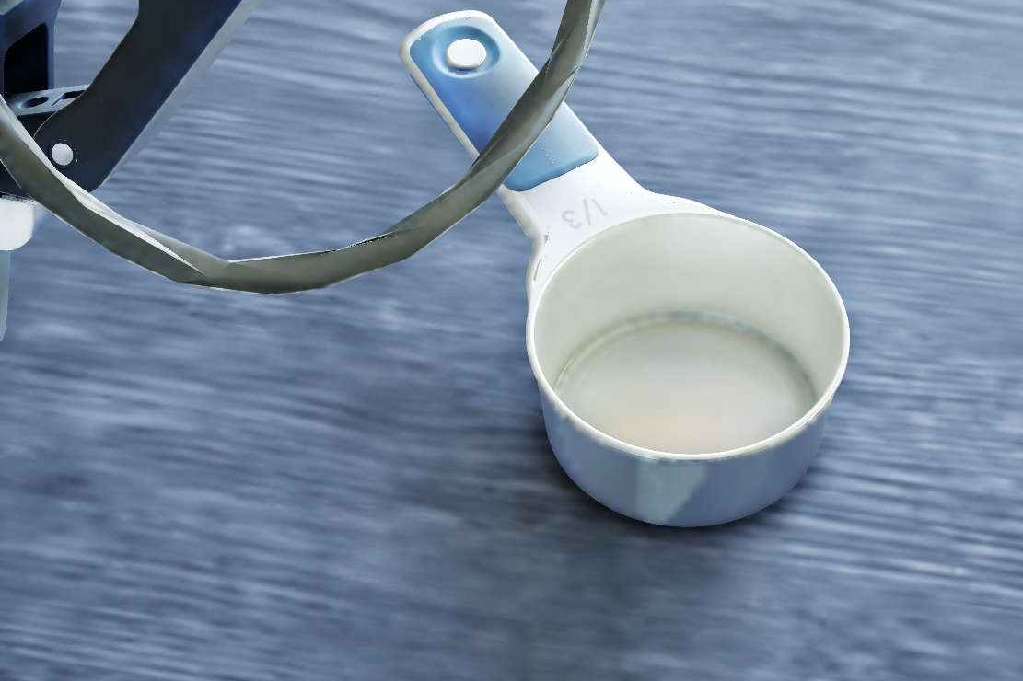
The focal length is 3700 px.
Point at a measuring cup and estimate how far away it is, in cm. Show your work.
Position in the image: (664, 357)
Edges: (527, 268), (818, 447)
Size in pixels = √((818 - 527)² + (447 - 268)²) = 342 px
Real size ≈ 7.0 cm
Distance from the camera = focal length · real size / size in pixels = 3700 · 7.0 / 342 = 75.7 cm
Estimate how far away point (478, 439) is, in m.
0.771
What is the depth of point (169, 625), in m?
0.740
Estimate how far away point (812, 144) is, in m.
0.826
